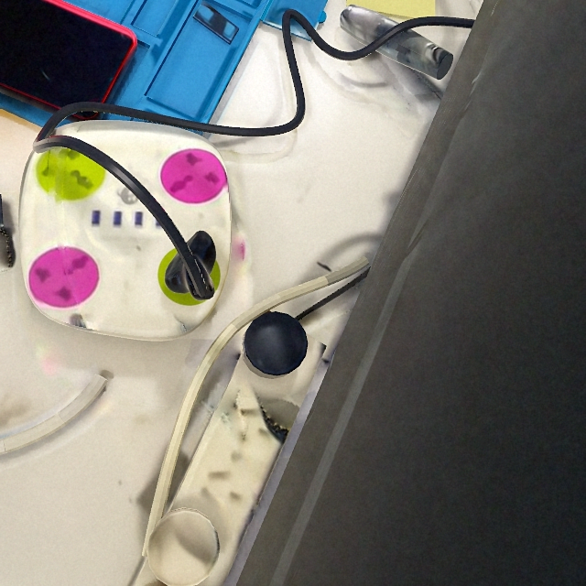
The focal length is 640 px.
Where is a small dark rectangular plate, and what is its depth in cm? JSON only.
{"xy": [224, 25], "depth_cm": 48.5}
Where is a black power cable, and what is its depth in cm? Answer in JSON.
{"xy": [111, 165], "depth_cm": 31.1}
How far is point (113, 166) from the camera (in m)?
0.311
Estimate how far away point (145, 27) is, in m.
0.475
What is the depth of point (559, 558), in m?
0.100
